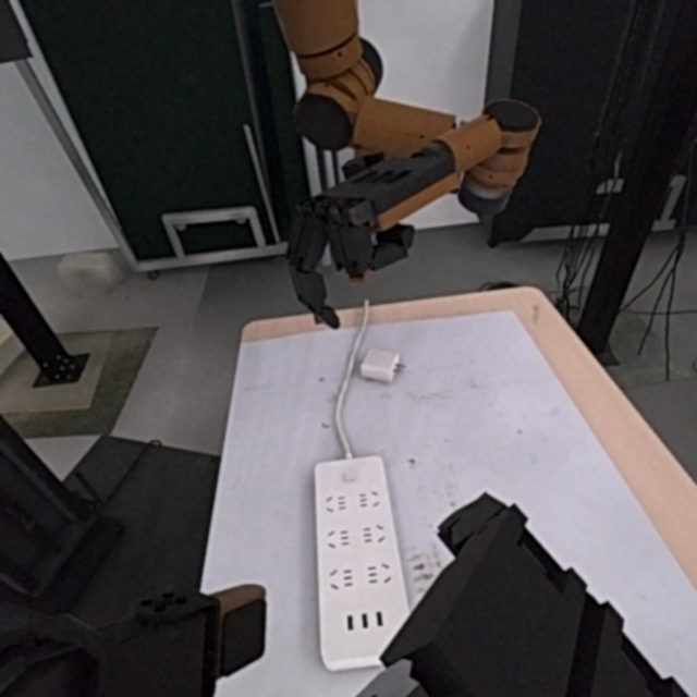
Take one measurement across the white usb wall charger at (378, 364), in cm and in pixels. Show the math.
Physical size ≈ 5.4 cm
Edges: (362, 361), (396, 368)
Size in the image = sqrt((396 - 362)^2 + (368 - 361)^2) = 35 px
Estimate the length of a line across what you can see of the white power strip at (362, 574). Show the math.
Physical size ≈ 21.4 cm
Edges: (359, 457), (366, 666)
Size in the image = sqrt((366 - 359)^2 + (666 - 457)^2) = 209 px
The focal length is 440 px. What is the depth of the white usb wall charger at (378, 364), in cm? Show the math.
Depth = focal length * physical size / size in the image = 440 * 5.4 / 35 = 67.9 cm
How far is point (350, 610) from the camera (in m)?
0.42
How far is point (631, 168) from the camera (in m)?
1.24
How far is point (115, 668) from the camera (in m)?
0.13
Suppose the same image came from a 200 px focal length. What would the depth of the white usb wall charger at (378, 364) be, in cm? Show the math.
Depth = focal length * physical size / size in the image = 200 * 5.4 / 35 = 30.9 cm
